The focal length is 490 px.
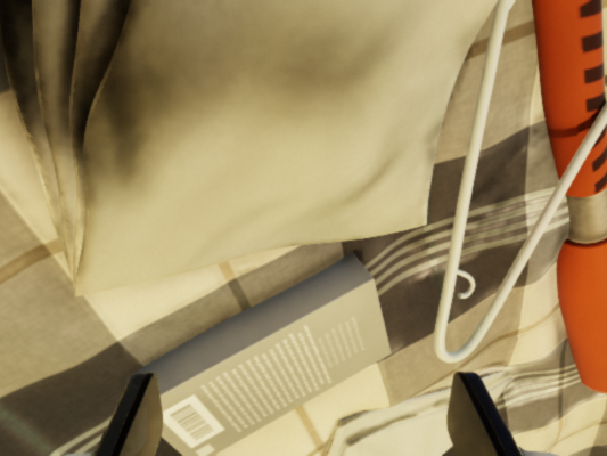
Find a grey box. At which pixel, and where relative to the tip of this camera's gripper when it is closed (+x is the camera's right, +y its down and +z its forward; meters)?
(321,349), offset (0.013, 0.042, 0.192)

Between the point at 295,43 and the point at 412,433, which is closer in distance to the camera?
the point at 295,43

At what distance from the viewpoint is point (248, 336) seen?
31.7 centimetres

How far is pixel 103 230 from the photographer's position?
0.697 feet

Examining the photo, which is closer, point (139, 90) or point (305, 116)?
point (139, 90)

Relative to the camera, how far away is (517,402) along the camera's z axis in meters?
0.619

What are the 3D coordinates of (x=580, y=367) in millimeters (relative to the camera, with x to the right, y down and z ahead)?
(328, 165, 585)

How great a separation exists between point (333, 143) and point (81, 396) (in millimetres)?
222

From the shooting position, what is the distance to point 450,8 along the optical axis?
22.1 centimetres

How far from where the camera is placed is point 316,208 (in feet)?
0.904

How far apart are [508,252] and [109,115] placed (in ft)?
1.128

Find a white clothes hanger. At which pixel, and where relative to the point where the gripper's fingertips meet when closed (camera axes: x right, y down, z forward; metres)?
[592,137], offset (0.186, -0.103, 0.163)

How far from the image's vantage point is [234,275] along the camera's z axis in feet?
1.002

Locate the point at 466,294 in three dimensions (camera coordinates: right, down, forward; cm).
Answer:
(10.3, 4.2, 31.0)

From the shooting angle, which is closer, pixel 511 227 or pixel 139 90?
pixel 139 90

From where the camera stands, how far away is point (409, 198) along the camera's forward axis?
0.980 ft

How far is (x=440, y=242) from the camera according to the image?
400 millimetres

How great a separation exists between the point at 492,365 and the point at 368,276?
300 mm

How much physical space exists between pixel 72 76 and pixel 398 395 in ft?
1.268
